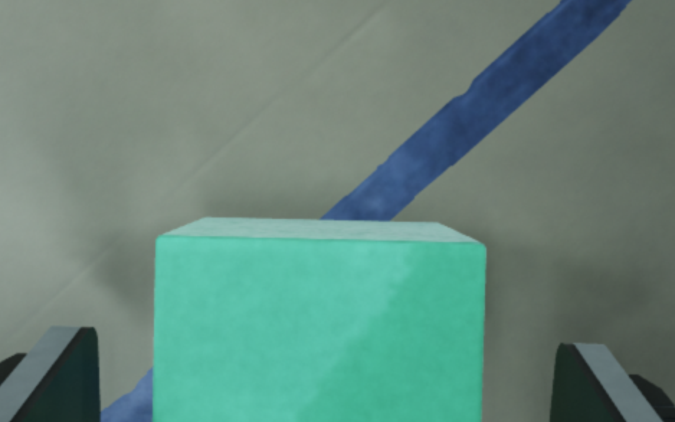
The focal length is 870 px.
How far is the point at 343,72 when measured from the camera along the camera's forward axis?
0.571ft

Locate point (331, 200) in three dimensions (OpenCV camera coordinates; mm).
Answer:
(-1, -2, 175)

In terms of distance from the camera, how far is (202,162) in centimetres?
17.4

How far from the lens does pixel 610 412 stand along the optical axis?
0.122 meters

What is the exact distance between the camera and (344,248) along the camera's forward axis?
12.6cm

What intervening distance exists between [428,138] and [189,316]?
0.069 metres

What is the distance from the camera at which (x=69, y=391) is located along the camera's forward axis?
5.25 inches

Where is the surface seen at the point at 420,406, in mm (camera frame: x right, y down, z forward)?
(12, 28, 127)

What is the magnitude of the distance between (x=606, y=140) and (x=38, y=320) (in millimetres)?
120

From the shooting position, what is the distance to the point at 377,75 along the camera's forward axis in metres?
0.174

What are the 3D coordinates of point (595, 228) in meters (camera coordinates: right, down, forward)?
(0.051, 0.003, 0.176)

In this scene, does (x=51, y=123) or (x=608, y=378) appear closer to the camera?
(x=608, y=378)

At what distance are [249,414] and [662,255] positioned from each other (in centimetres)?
9.5

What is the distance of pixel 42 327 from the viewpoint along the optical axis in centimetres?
17.6

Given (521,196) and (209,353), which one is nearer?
(209,353)

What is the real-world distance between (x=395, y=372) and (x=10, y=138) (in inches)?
3.75

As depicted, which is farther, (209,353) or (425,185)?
(425,185)

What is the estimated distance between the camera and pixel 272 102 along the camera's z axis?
174 millimetres

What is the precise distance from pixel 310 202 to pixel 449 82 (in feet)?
0.120

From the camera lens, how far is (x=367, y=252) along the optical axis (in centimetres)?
12.6

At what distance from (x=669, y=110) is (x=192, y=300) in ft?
0.346
